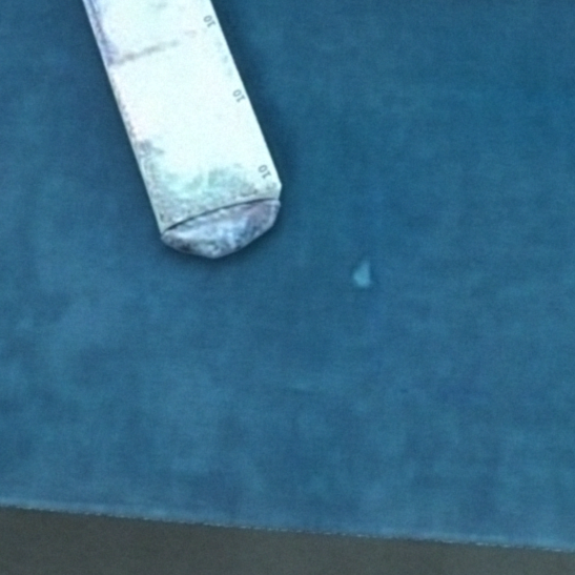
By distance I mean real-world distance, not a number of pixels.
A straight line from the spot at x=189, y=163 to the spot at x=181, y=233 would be 45 mm long.
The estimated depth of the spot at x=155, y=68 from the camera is 930 mm.
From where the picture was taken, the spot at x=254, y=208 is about 909 mm away.
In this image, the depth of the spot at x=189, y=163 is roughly 913 mm.
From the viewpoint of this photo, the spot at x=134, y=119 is 920 mm away.
